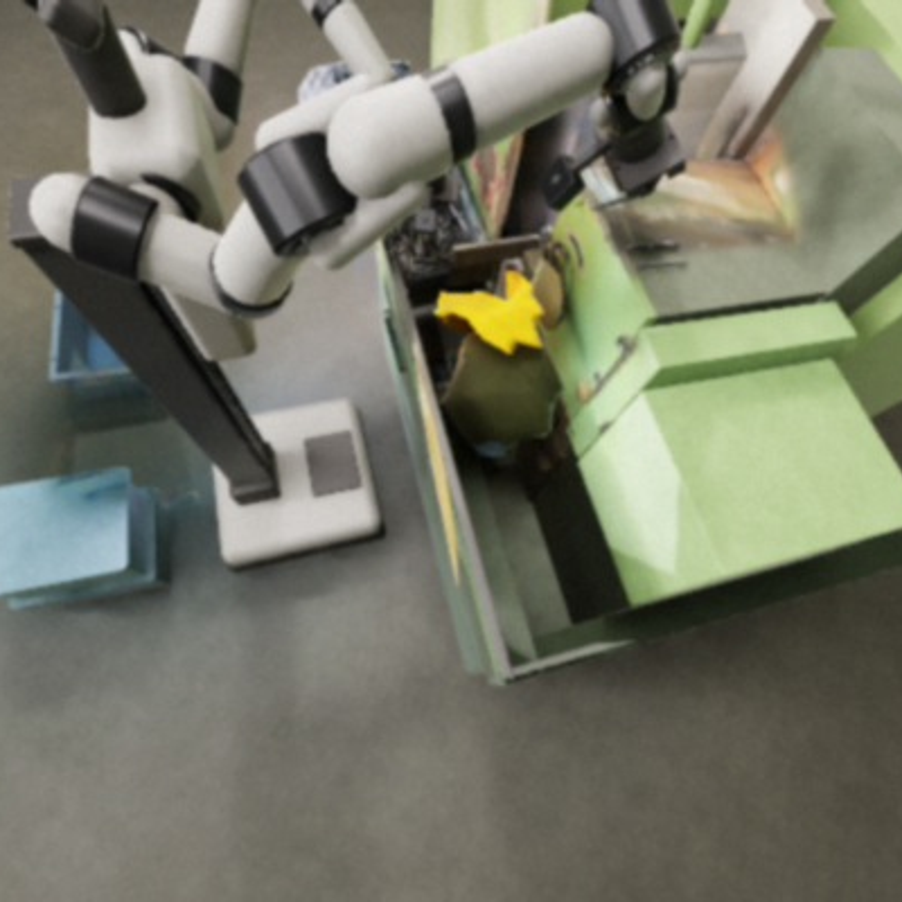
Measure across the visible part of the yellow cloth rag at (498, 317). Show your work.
Real span ≈ 13.8 cm
Edges: (459, 331), (538, 304)
Span in pixels = √((538 - 459)² + (331 - 304)²) = 83 px
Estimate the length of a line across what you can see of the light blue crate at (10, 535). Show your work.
Real span ≈ 30.2 cm
Edges: (43, 480), (61, 590)
Span in pixels = √((61 - 43)² + (590 - 480)²) = 111 px
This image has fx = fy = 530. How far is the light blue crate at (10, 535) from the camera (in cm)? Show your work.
Depth = focal length × real span / span in pixels = 530 × 30.2 / 111 = 144.2 cm
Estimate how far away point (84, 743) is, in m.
1.485
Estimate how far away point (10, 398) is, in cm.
186.5
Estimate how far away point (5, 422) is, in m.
1.828
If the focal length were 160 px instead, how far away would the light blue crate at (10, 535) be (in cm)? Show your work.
Depth = focal length × real span / span in pixels = 160 × 30.2 / 111 = 43.5 cm
